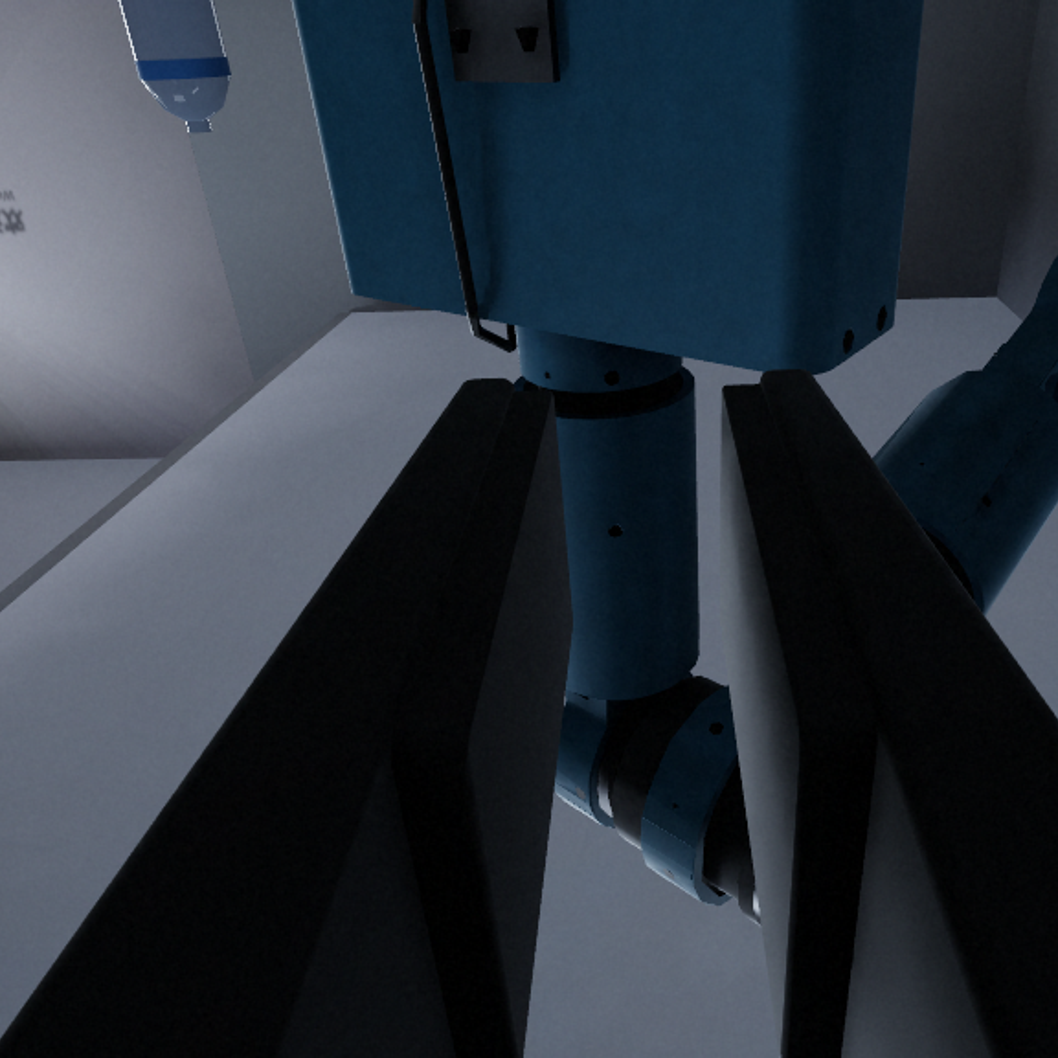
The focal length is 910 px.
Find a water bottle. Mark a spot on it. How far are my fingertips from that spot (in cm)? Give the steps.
Where the fingertips would meet: at (642, 510), depth ≈ 7.6 cm
Water bottle: at (166, 56), depth ≈ 154.6 cm
Forward = object depth − fingertip depth = 154.6 − 7.6 = 147.0 cm
Right of the fingertips ≈ -84.5 cm
Down from the fingertips ≈ -80.4 cm
Distance = √(forward² + right² + down²) = √(147.0² + (-84.5)² + (-80.4)²) = 187.7 cm
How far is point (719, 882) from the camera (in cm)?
25.4
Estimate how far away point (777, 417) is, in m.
0.06
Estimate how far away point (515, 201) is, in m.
0.20
